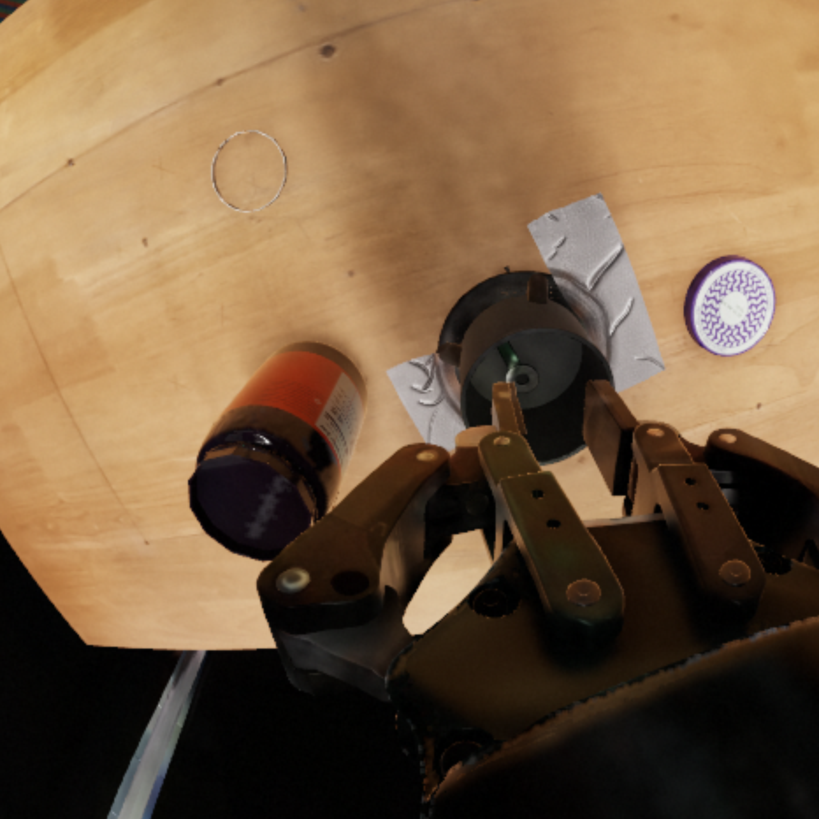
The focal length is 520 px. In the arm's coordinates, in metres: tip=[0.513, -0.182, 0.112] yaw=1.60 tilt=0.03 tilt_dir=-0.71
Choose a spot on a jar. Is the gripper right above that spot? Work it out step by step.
Jar: at (236, 498)
Spot straight below the gripper: (520, 333)
Gap right in the picture ≈ -0.131 m
Gap up in the picture ≈ -0.059 m
Picture right, in the arm's axes = (cos(yaw), sin(yaw)) = (cos(1.60), sin(1.60)) = (-0.029, 1.000)
Picture up, in the arm's axes = (-sin(yaw), cos(yaw)) = (-1.000, -0.029)
Move = gap right × picture right + gap up × picture up = -0.131 × (-0.029, 1.000) + (-0.059) × (-1.000, -0.029) = (0.063, -0.129) m
Goal = tip + move = (0.513, -0.182) + (0.063, -0.129) = (0.576, -0.311) m
Distance to move = √(0.063² + (-0.129)²) = 0.144 m
Lined up (within 0.02 m)? 0.144 ≥ 0.02, so no
